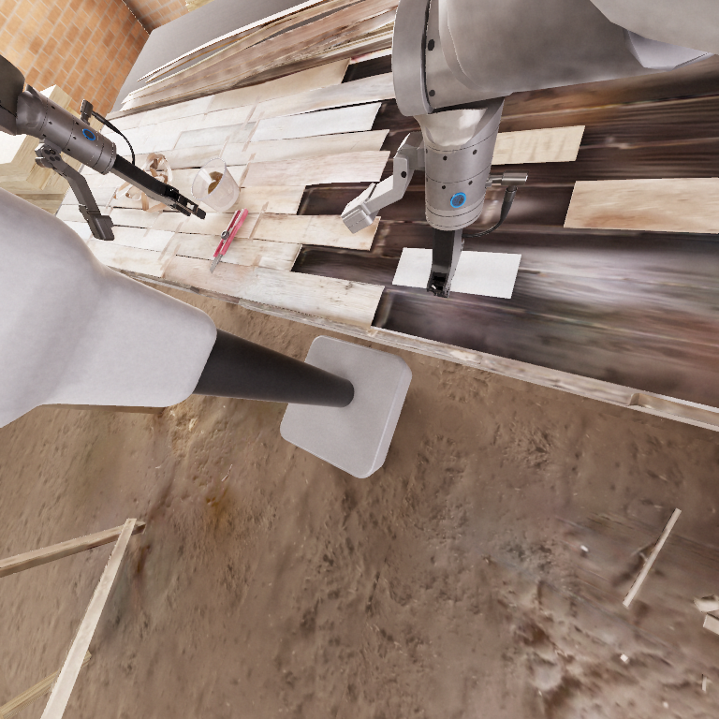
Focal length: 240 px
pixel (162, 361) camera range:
30.1 cm
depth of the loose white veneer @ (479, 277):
37.5 cm
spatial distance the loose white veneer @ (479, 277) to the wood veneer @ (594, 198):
18.8 cm
